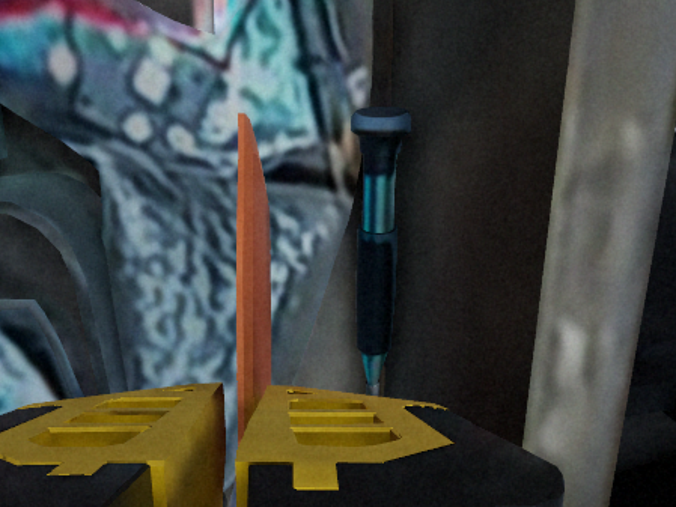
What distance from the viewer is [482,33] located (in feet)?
0.437

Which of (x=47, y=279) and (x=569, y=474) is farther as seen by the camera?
(x=47, y=279)

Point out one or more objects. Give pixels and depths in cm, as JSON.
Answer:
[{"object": "orange packet", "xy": [253, 372], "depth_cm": 9.8}, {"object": "dark screwdriver", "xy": [375, 130], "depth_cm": 18.6}]

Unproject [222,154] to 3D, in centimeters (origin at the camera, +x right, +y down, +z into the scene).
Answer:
(-3.7, -3.1, 19.5)

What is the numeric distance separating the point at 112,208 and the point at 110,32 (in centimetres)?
4.9

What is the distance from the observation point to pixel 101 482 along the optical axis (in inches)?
1.74

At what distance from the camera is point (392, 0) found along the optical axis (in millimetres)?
211

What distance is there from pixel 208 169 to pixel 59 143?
0.170 feet

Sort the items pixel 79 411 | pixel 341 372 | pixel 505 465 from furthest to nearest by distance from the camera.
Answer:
pixel 341 372
pixel 79 411
pixel 505 465

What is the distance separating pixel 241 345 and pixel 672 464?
2.555 ft

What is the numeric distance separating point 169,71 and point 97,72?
0.069ft

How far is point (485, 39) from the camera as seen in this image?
13.2 centimetres

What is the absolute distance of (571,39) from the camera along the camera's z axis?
0.098m

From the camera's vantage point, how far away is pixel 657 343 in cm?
69.2

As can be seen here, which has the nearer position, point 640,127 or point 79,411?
point 79,411

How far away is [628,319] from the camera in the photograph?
0.373 feet

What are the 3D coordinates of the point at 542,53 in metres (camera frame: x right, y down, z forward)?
(0.034, -0.033, 0.107)

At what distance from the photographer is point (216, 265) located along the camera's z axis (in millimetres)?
188
